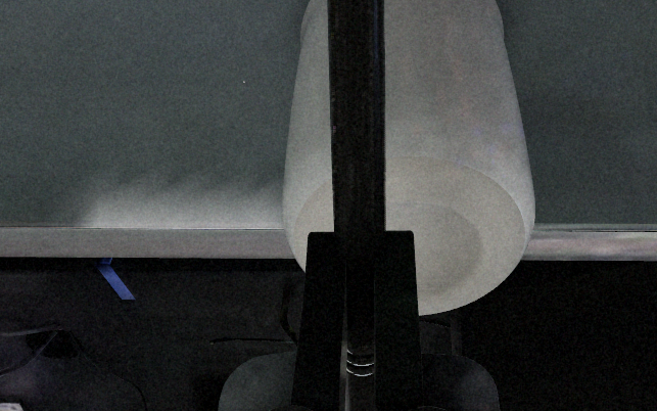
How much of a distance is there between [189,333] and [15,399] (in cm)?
44.8

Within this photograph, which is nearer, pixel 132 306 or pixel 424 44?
pixel 424 44

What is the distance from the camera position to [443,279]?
239 mm

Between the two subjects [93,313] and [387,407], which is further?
[93,313]

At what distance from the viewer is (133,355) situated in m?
1.417

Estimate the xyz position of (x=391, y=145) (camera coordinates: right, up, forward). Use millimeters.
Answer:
(19, 17, 207)

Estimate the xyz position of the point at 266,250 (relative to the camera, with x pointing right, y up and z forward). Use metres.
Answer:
(-0.035, -0.025, 0.418)

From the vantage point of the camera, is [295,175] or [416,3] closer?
[295,175]

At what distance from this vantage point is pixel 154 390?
4.917ft

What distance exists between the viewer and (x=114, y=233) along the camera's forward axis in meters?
0.415

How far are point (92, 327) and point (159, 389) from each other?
8.53 inches

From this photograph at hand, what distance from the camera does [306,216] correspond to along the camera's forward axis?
0.223 m

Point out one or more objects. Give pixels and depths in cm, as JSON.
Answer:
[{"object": "dark pen", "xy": [368, 208], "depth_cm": 12.4}]

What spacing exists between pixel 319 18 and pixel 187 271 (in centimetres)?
100.1

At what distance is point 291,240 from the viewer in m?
0.235

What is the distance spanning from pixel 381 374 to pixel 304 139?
126 mm

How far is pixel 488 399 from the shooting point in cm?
11.2

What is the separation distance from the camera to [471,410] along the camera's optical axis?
112 mm
